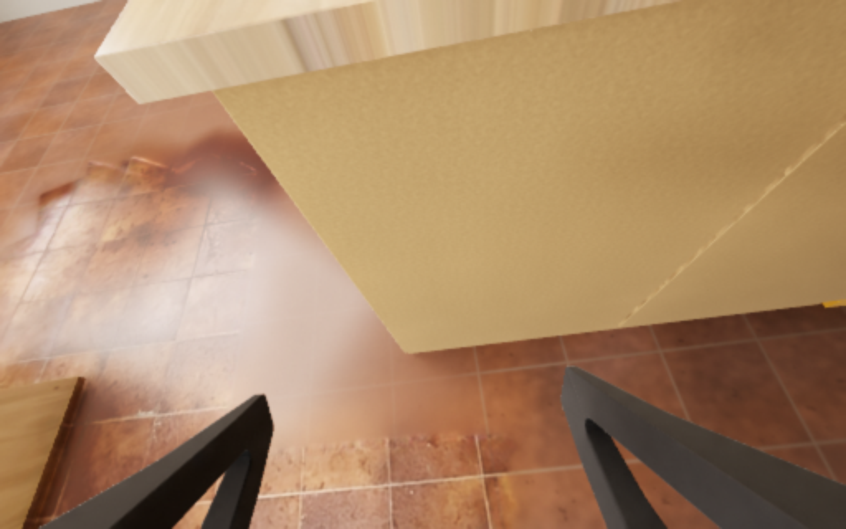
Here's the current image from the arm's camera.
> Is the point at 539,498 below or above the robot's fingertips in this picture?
Below
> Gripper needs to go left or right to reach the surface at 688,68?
Right
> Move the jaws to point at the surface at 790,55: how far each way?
Right 27.0 centimetres, then up 11.6 centimetres
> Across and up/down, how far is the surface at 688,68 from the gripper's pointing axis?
Right 20.0 centimetres, then up 10.7 centimetres
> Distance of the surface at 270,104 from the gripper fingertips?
23.3 centimetres
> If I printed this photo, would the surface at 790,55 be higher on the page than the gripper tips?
Yes
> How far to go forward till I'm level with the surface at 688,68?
19.4 centimetres
